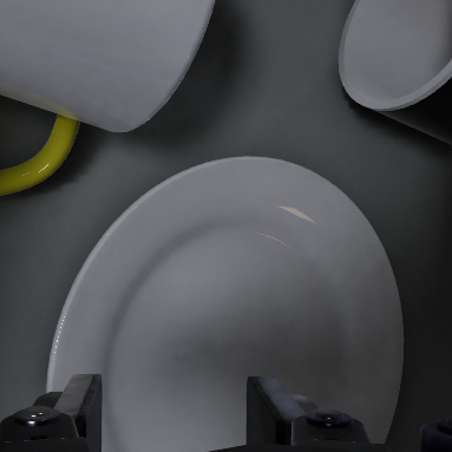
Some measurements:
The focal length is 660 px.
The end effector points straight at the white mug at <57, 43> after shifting 3 cm left and 10 cm up.
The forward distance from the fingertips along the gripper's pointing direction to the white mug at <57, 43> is 4 cm.
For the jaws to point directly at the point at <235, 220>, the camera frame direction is up.
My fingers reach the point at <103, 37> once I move 2 cm left, 10 cm up and 4 cm forward.
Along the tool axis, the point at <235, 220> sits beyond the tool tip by 14 cm.
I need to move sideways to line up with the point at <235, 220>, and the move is 3 cm right.
